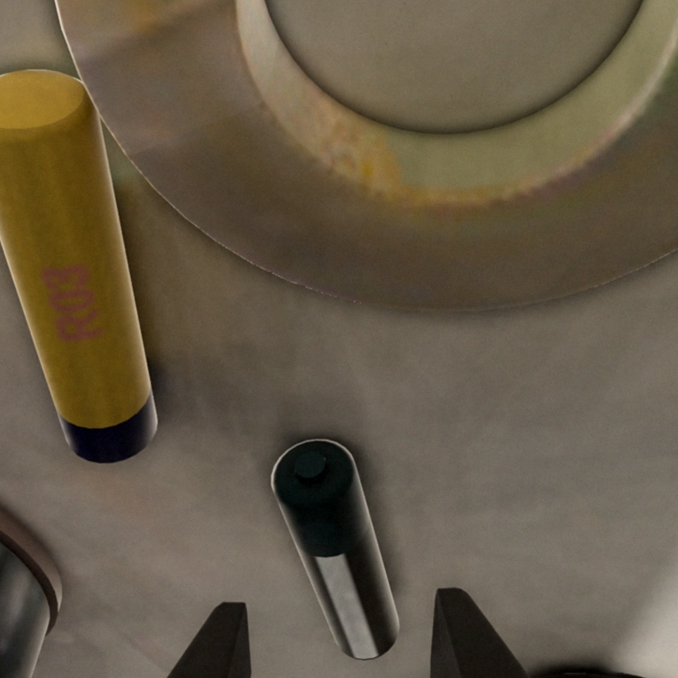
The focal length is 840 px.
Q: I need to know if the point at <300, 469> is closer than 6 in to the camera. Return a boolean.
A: True
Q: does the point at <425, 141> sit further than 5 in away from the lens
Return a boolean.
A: False
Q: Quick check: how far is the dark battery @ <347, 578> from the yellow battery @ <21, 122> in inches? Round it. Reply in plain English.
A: My estimate is 3 in.
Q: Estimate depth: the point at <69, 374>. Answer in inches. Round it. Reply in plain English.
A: Around 3 in.
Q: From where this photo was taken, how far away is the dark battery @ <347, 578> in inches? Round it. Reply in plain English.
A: 4 in.
